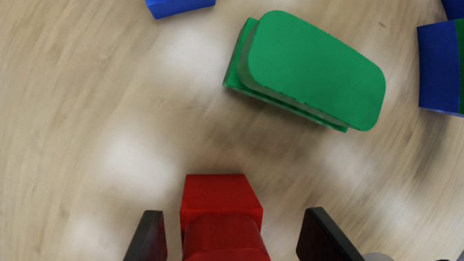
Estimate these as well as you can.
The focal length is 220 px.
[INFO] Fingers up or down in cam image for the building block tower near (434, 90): Up
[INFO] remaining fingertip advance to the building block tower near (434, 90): 2.6 centimeters
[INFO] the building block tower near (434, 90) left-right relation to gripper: Right
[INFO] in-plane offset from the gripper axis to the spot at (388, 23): Right 11.1 centimeters / up 10.9 centimeters
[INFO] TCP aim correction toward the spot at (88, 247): Left 9.2 centimeters / down 4.6 centimeters
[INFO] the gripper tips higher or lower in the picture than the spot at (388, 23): Lower
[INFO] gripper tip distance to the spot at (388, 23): 16.1 centimeters
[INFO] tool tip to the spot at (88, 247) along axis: 3.6 centimeters
